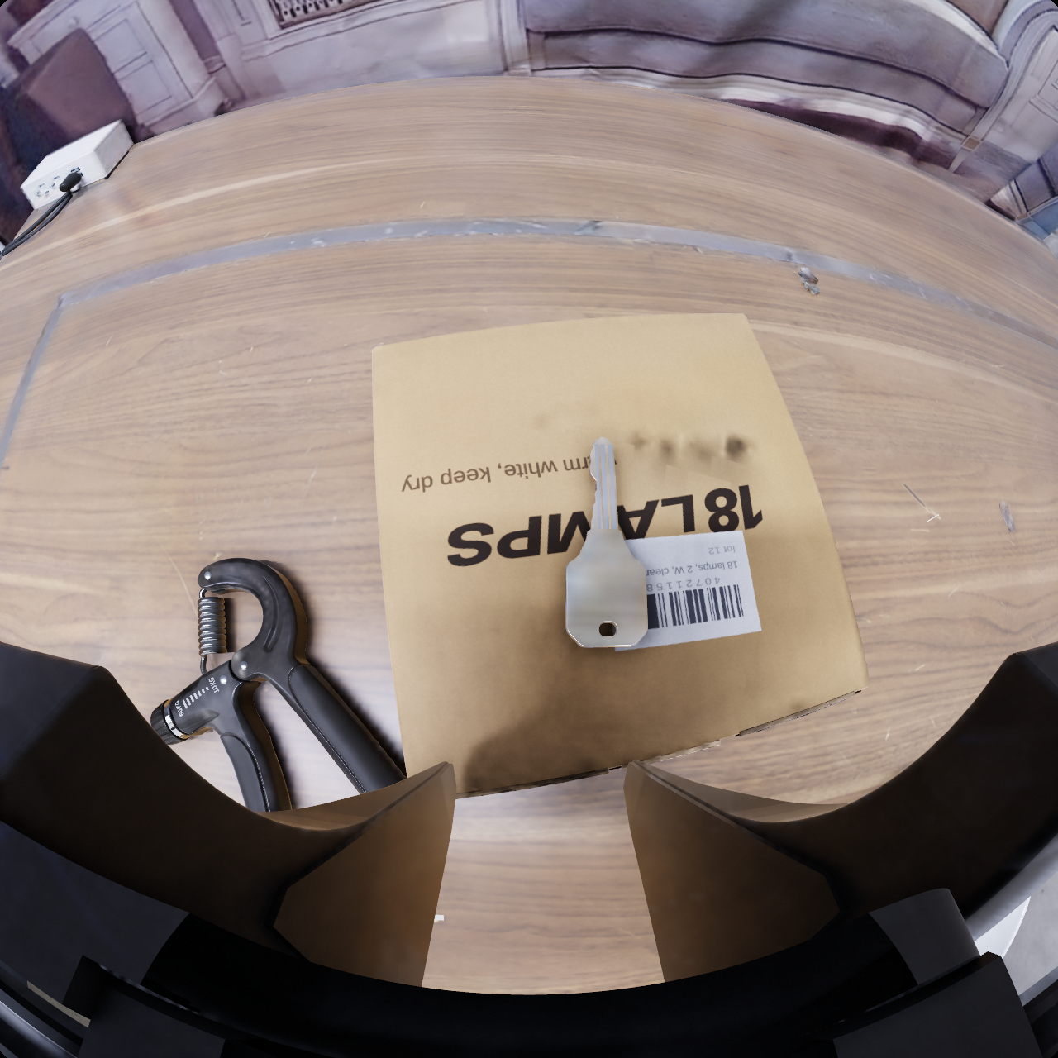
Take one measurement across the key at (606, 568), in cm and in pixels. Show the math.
Real size ≈ 6.5 cm
Endpoints: (606, 438), (606, 647)
Apparent size = 647 - 438 = 209 px
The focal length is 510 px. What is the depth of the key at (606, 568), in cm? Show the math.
Distance from the camera = focal length * real size / apparent size = 510 * 6.5 / 209 = 15.9 cm
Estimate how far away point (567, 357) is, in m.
0.17
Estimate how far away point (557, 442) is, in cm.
16.6
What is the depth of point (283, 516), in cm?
24.0
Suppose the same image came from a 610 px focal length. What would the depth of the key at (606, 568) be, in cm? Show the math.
Distance from the camera = focal length * real size / apparent size = 610 * 6.5 / 209 = 19.0 cm
